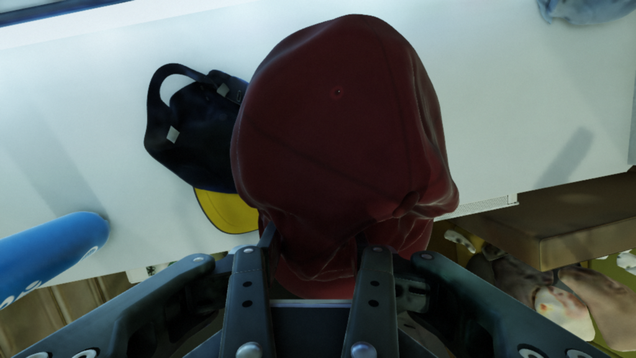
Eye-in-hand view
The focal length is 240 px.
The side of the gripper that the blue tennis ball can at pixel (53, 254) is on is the left.
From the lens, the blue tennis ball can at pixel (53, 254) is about 312mm away.
